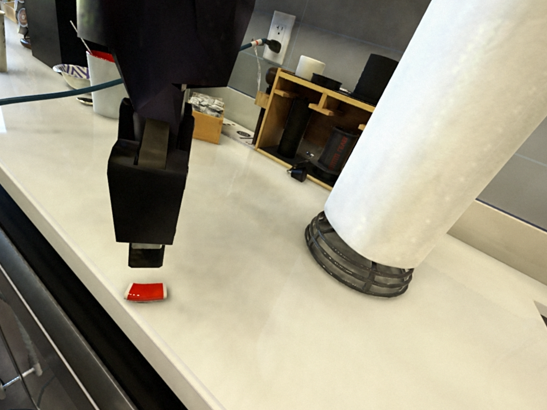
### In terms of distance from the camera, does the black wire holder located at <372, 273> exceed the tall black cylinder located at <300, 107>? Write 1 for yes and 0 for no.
0

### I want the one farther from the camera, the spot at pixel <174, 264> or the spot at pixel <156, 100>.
spot at pixel <174, 264>

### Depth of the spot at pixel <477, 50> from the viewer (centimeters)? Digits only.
21.3

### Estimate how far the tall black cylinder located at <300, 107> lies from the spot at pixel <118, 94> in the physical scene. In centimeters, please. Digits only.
39.5

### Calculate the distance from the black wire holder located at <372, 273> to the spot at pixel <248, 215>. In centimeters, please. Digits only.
19.2

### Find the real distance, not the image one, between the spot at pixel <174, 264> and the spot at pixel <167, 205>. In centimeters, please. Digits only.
17.8

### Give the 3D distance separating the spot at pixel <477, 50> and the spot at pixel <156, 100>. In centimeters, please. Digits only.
25.6

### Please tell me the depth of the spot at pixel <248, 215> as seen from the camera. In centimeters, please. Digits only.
38.4

